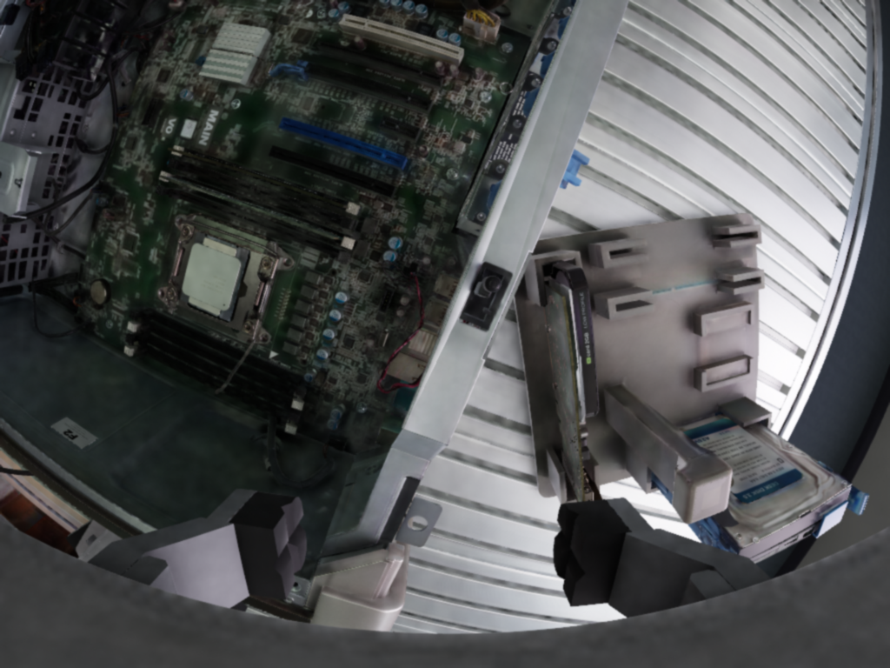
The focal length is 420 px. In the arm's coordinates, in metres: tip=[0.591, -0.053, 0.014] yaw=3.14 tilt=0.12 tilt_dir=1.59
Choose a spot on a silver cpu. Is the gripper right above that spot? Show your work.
Silver cpu: pixel (208, 253)
Where the gripper would land: (432, 433)
Error right in the picture ≈ -0.157 m
Error up in the picture ≈ 0.055 m
Picture right, in the arm's axes = (cos(yaw), sin(yaw)) = (cos(3.14), sin(3.14)) = (-1.000, 0.002)
Picture up, in the arm's axes = (-sin(yaw), cos(yaw)) = (-0.002, -1.000)
Move = error right × picture right + error up × picture up = -0.157 × (-1.000, 0.002) + 0.055 × (-0.002, -1.000) = (0.157, -0.055) m
New position = tip + move = (0.591, -0.053) + (0.157, -0.055) = (0.748, -0.108) m
Distance to move = √(0.157² + (-0.055)²) = 0.166 m
Lined up (within 0.02 m)? 0.166 ≥ 0.02, so no
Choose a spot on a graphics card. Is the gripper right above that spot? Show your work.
Graphics card: pixel (567, 344)
Where the gripper would land: (432, 433)
Error right in the picture ≈ 0.072 m
Error up in the picture ≈ 0.008 m
Picture right, in the arm's axes = (cos(yaw), sin(yaw)) = (cos(3.14), sin(3.14)) = (-1.000, 0.002)
Picture up, in the arm's axes = (-sin(yaw), cos(yaw)) = (-0.002, -1.000)
Move = error right × picture right + error up × picture up = 0.072 × (-1.000, 0.002) + 0.008 × (-0.002, -1.000) = (-0.072, -0.008) m
New position = tip + move = (0.591, -0.053) + (-0.072, -0.008) = (0.519, -0.061) m
Distance to move = √((-0.072)² + (-0.008)²) = 0.072 m
Lined up (within 0.02 m)? 0.072 ≥ 0.02, so no
